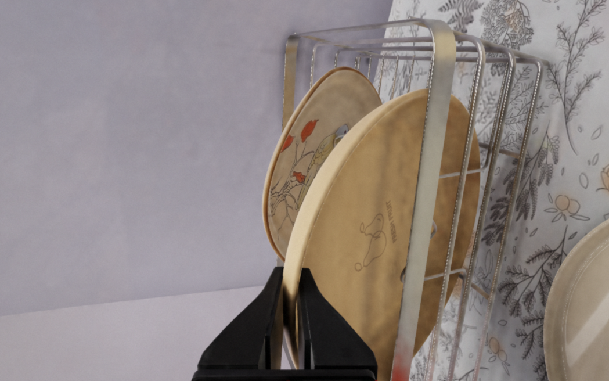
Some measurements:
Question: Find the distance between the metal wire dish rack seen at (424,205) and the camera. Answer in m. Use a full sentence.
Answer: The camera sees the metal wire dish rack seen at (424,205) at a depth of 0.244 m.

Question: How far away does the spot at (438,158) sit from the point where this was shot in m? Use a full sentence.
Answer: In this image, the depth of the spot at (438,158) is roughly 0.237 m.

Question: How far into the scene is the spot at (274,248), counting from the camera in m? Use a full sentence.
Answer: The camera sees the spot at (274,248) at a depth of 0.341 m.

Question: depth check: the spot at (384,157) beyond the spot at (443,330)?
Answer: no

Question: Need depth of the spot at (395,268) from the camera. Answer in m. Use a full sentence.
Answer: The estimated depth of the spot at (395,268) from the camera is 0.303 m.

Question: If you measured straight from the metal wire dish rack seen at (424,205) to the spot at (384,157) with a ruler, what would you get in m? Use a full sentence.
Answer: The real-world distance between the metal wire dish rack seen at (424,205) and the spot at (384,157) is approximately 0.037 m.

